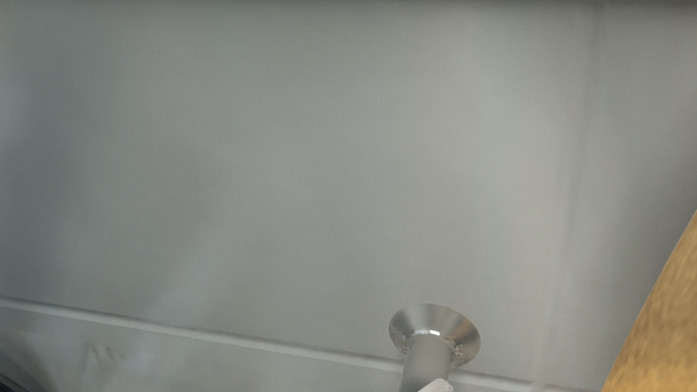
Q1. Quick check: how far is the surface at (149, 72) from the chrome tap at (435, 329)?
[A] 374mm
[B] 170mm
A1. [B]

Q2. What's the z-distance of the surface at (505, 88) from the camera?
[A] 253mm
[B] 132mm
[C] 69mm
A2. [A]

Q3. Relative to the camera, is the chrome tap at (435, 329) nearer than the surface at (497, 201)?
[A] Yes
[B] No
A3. [B]

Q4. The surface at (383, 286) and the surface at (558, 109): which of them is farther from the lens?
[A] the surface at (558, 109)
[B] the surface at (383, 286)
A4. [B]

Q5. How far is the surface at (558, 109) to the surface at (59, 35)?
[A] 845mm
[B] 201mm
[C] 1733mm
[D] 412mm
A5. [B]

